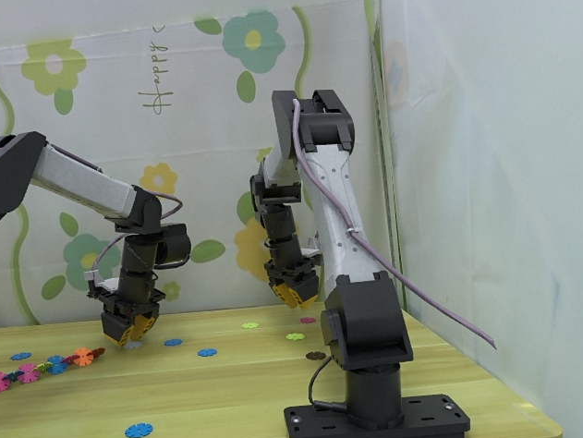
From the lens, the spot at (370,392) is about five hundred fifty-six millimetres away.
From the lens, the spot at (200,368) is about eight hundred nine millimetres away.
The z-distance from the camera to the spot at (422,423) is five hundred sixty-eight millimetres.
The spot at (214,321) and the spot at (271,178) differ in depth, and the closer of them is the spot at (271,178).
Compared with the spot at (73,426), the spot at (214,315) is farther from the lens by four hundred forty-seven millimetres.
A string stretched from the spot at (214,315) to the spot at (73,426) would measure four hundred sixty-four millimetres.
